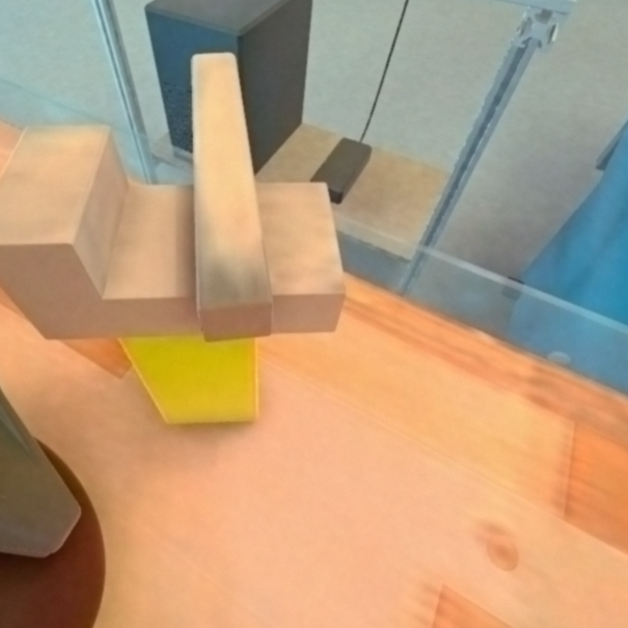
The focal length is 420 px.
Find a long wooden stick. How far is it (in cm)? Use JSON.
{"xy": [218, 104], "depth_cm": 8.6}
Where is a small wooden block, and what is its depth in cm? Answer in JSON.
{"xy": [79, 208], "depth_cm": 6.3}
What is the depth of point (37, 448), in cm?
7.7
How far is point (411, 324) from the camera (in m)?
0.153
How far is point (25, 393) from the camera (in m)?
0.136
